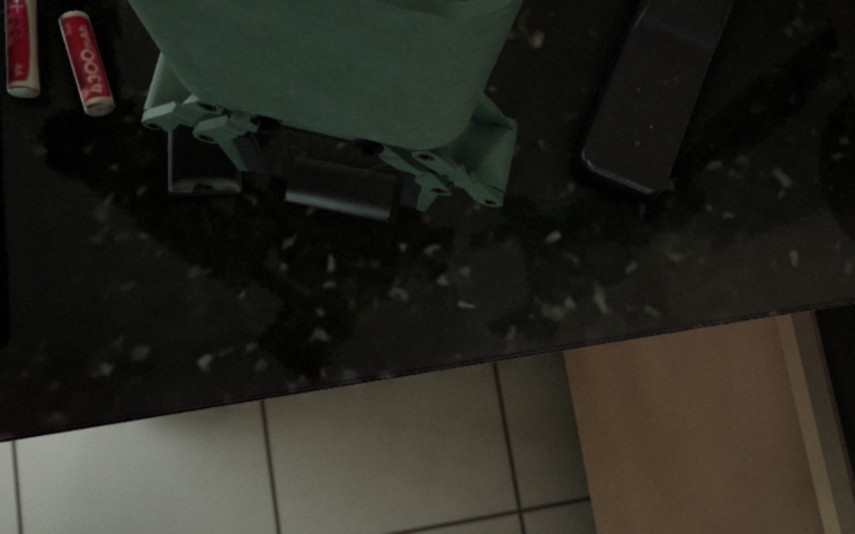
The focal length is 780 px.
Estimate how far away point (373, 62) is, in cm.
18.5
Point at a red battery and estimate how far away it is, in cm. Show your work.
Location: (89, 75)
Edges: (71, 11), (102, 115)
Apparent span = √((102 − 71)² + (115 − 11)²) = 109 px
Real span ≈ 5.3 cm
Distance from the camera = focal length × real span / apparent span = 780 × 5.3 / 109 = 37.9 cm
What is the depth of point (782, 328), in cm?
66.9
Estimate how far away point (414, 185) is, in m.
0.317
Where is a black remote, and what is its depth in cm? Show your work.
Location: (637, 121)
Edges: (607, 71), (694, 103)
Apparent span = √((694 − 607)² + (103 − 71)²) = 93 px
Real span ≈ 4.8 cm
Distance from the camera = focal length × real span / apparent span = 780 × 4.8 / 93 = 40.3 cm
